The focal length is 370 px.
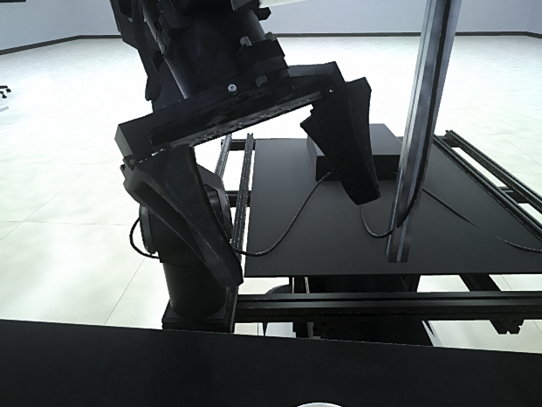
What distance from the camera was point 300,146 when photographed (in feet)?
3.544

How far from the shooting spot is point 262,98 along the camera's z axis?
22.5 cm

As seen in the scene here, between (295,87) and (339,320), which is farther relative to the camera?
(339,320)

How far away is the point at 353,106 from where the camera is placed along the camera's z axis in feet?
0.726

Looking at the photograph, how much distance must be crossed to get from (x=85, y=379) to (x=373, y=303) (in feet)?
1.228

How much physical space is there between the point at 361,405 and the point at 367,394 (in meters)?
0.014

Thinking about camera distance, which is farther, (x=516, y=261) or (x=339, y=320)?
(x=516, y=261)

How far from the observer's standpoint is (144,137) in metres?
0.173

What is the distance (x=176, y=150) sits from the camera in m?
0.160

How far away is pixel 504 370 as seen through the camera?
14.53 inches

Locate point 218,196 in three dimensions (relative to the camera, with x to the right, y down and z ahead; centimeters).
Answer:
(-6.0, -0.8, 42.3)

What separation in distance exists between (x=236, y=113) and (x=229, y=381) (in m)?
0.265

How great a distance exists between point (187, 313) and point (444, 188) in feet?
2.137

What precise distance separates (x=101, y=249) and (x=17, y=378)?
1560 millimetres

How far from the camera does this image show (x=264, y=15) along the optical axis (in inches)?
8.27

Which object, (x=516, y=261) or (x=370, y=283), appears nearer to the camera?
(x=516, y=261)

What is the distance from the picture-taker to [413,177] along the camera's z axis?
0.543 meters

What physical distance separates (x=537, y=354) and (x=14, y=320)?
576 millimetres

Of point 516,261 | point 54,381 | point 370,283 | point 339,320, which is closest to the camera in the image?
point 54,381

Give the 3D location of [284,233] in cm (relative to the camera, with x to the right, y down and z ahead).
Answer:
(2.5, 5.5, 68.1)

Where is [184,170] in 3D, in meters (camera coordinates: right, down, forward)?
(-0.038, -0.015, 0.164)

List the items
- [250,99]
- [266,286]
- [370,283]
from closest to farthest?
[250,99] → [370,283] → [266,286]

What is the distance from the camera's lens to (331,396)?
1.138 ft
